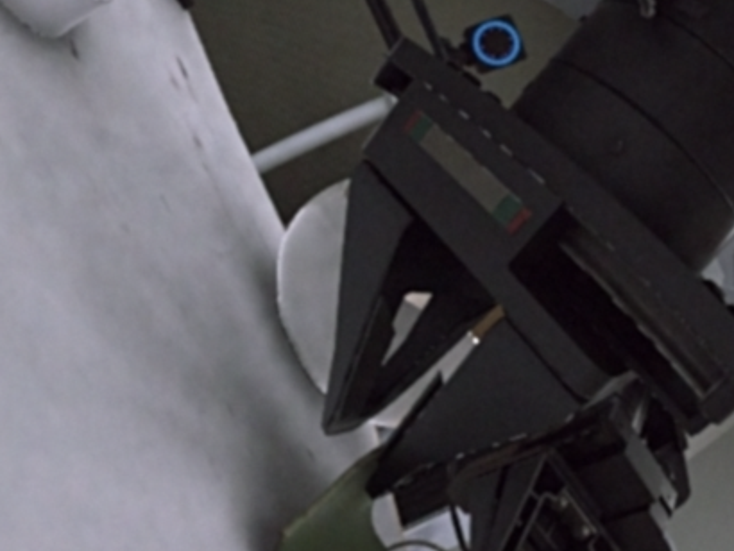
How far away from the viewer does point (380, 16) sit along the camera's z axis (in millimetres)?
1074

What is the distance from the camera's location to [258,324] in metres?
0.195

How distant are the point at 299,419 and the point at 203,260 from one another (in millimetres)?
71

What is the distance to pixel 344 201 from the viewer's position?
0.219 metres

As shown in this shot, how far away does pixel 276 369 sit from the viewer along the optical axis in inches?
7.39

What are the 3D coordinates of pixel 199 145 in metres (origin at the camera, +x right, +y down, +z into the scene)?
(-0.086, -0.066, 0.233)

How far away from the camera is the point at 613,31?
74 millimetres

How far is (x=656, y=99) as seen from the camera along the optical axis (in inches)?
2.65

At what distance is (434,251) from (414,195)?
0.058ft

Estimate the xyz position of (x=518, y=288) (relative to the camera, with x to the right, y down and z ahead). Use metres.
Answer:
(0.024, 0.002, 0.076)

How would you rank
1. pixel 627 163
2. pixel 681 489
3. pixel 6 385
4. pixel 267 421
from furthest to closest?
pixel 681 489
pixel 267 421
pixel 627 163
pixel 6 385

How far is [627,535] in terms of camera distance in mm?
171

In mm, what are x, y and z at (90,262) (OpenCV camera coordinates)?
(-56, -4, 88)

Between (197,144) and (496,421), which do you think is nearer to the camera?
(496,421)

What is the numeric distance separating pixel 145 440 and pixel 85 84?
0.324 feet

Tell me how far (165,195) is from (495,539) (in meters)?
0.176

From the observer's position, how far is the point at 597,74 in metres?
0.074

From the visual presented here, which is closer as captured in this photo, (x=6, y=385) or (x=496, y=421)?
(x=6, y=385)

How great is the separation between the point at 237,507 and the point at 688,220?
108mm

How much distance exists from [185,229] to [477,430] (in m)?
0.119

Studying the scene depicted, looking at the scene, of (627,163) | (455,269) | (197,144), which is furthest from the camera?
(197,144)

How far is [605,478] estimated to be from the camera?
6.97 inches
